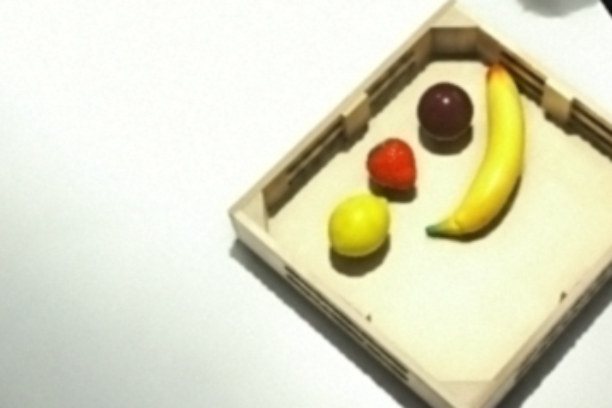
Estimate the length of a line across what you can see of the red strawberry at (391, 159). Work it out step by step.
Physical size ~ 4.5 cm
Endpoints: (391, 138), (391, 187)
Size in pixels = 187 - 138 = 49 px
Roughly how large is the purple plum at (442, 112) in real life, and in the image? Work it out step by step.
Physical size ~ 5.2 cm
Endpoints: (424, 131), (464, 91)
Size in pixels = sqrt((464 - 424)**2 + (131 - 91)**2) = 57 px
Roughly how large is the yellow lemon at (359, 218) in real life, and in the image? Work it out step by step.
Physical size ~ 5.4 cm
Endpoints: (359, 195), (359, 256)
Size in pixels = 256 - 195 = 61 px
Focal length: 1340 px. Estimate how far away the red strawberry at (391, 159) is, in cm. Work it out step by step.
Distance = focal length * physical size / size in pixels = 1340 * 4.5 / 49 = 123.1 cm
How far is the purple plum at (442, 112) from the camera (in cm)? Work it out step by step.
Distance = focal length * physical size / size in pixels = 1340 * 5.2 / 57 = 122.2 cm
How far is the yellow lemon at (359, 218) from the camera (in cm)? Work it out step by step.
Distance = focal length * physical size / size in pixels = 1340 * 5.4 / 61 = 118.6 cm
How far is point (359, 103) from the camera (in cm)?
123.1
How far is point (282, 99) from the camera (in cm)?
129.4
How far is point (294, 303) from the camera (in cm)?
119.4
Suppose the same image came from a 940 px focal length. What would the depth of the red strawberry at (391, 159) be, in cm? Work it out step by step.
Distance = focal length * physical size / size in pixels = 940 * 4.5 / 49 = 86.3 cm
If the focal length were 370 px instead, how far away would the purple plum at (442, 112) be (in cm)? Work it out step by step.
Distance = focal length * physical size / size in pixels = 370 * 5.2 / 57 = 33.8 cm
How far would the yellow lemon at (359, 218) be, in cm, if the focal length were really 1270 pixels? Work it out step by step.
Distance = focal length * physical size / size in pixels = 1270 * 5.4 / 61 = 112.4 cm
